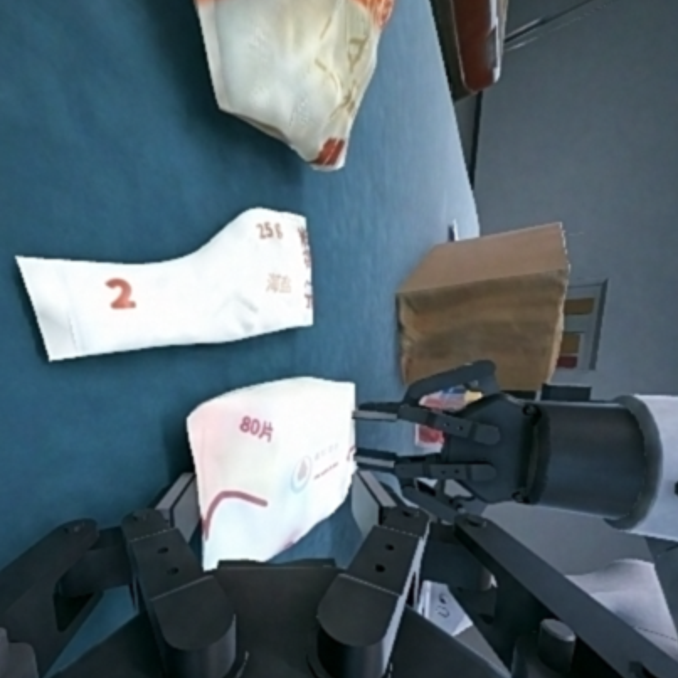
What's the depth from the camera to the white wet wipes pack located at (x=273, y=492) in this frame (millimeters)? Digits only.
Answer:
143
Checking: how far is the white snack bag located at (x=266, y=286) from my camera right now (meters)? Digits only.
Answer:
0.166
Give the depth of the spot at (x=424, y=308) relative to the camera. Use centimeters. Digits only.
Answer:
41.1
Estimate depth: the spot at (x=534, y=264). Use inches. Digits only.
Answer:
15.2
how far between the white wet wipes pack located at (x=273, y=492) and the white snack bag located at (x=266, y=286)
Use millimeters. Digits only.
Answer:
105
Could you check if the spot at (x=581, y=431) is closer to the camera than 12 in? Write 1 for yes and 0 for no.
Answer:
1
